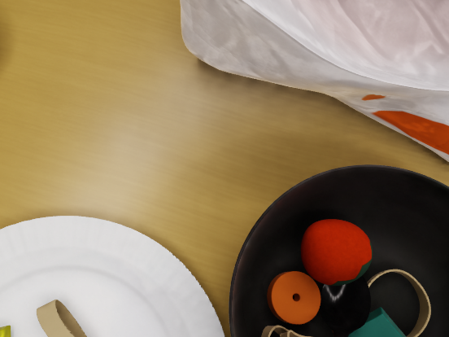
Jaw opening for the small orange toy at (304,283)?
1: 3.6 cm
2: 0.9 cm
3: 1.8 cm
1
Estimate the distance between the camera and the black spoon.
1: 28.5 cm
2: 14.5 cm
1
